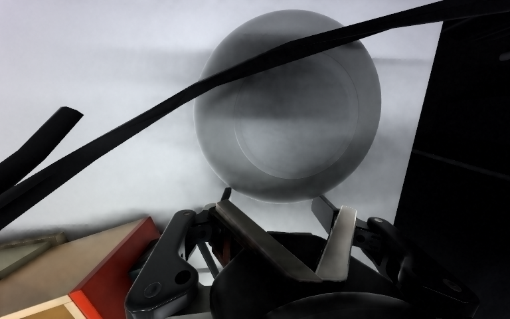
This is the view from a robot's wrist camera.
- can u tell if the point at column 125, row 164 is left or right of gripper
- left
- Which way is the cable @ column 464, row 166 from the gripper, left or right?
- right
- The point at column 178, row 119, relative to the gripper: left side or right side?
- left
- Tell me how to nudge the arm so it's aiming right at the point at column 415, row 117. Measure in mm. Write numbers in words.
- right: one hundred fifty-nine millimetres, up: eighty-one millimetres
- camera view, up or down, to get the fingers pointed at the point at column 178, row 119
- up
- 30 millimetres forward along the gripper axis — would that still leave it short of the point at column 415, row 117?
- no
